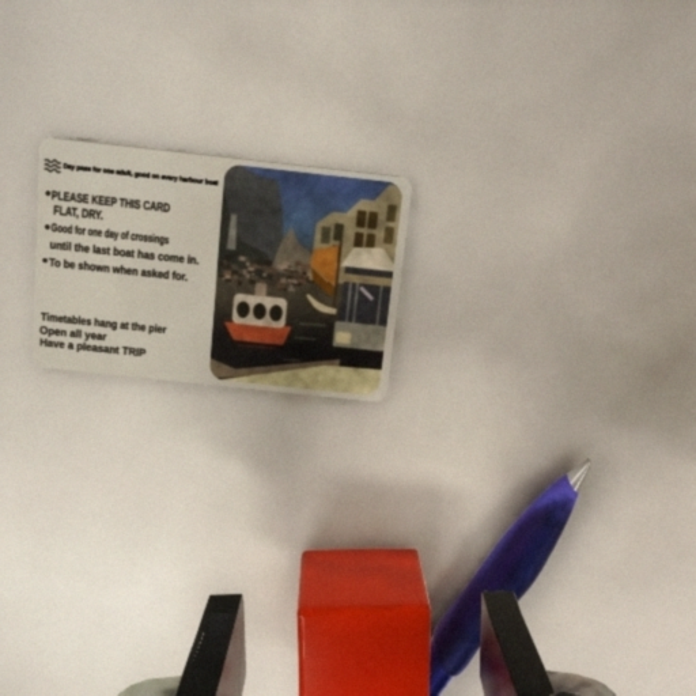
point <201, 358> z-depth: 19.3 cm
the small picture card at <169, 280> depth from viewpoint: 18.9 cm
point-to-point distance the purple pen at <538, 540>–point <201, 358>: 9.2 cm
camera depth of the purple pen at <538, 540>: 19.3 cm
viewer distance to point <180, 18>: 17.9 cm
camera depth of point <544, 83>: 18.2 cm
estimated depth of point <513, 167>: 18.6 cm
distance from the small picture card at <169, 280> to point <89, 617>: 9.1 cm
